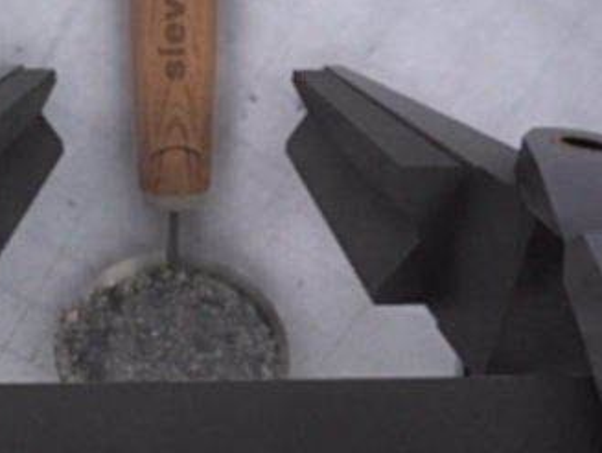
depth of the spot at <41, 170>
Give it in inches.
~3.2 inches
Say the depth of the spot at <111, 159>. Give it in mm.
~120 millimeters
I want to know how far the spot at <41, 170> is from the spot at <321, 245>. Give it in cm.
~9.0 centimeters
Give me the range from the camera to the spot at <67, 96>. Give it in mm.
~110 millimeters
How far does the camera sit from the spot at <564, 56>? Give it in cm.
~14.5 centimeters
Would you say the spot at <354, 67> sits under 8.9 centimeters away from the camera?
no
